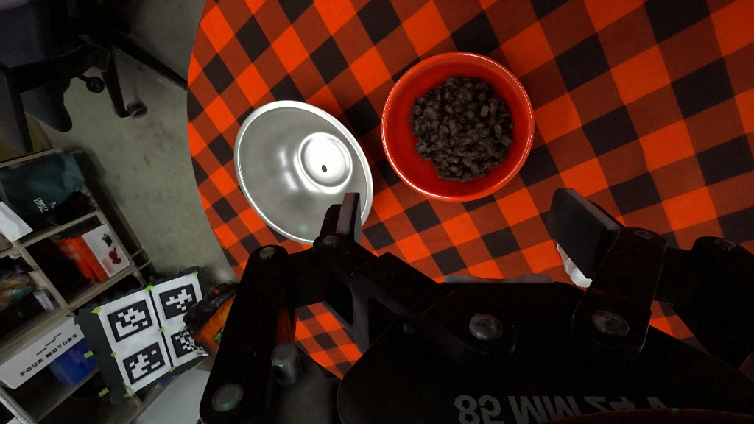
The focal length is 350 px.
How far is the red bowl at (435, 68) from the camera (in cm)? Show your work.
Physical span ≈ 16.1 cm
Opposite edges: (380, 126), (534, 126)
Span in the image = 534 - 380 = 154 px
Distance from the camera = focal length × physical span / span in the image = 350 × 16.1 / 154 = 36.6 cm
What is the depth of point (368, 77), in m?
0.430
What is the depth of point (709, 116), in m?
0.341
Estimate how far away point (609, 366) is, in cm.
6.7
